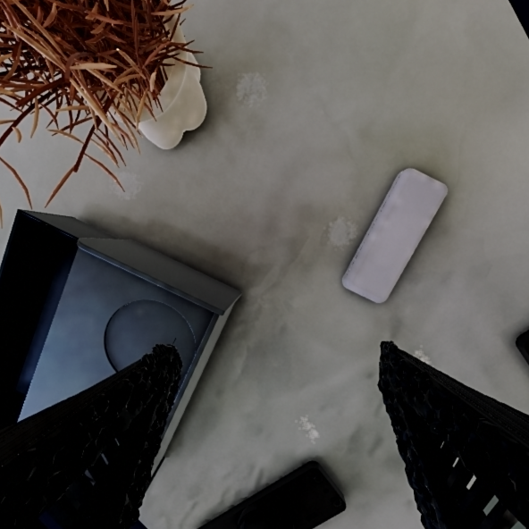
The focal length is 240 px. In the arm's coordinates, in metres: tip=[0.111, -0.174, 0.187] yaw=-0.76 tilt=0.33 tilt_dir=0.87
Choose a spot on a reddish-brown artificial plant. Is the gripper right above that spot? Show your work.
Reddish-brown artificial plant: pixel (69, 18)
Spot straight below the gripper: (280, 286)
Gap right in the picture ≈ -0.107 m
Gap up in the picture ≈ 0.163 m
Picture right, in the arm's axes = (cos(yaw), sin(yaw)) = (cos(-0.76), sin(-0.76)) = (0.725, -0.689)
Picture up, in the arm's axes = (-sin(yaw), cos(yaw)) = (0.689, 0.725)
Move = gap right · picture right + gap up · picture up = -0.107 · (0.725, -0.689) + 0.163 · (0.689, 0.725) = (0.035, 0.192) m
Goal = tip + move = (0.111, -0.174) + (0.035, 0.192) = (0.146, 0.018) m
Distance to move = √(0.035² + 0.192²) = 0.195 m
Lined up (within 0.02 m)? 0.195 ≥ 0.02, so no
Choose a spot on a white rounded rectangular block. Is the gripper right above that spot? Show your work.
White rounded rectangular block: pixel (415, 194)
Spot straight below the gripper: (280, 286)
Gap right in the picture ≈ 0.134 m
Gap up in the picture ≈ 0.093 m
Picture right, in the arm's axes = (cos(yaw), sin(yaw)) = (cos(-0.76), sin(-0.76)) = (0.725, -0.689)
Picture up, in the arm's axes = (-sin(yaw), cos(yaw)) = (0.689, 0.725)
Move = gap right · picture right + gap up · picture up = 0.134 · (0.725, -0.689) + 0.093 · (0.689, 0.725) = (0.161, -0.025) m
Goal = tip + move = (0.111, -0.174) + (0.161, -0.025) = (0.272, -0.199) m
Distance to move = √(0.161² + (-0.025)²) = 0.163 m
Lined up (within 0.02 m)? 0.163 ≥ 0.02, so no
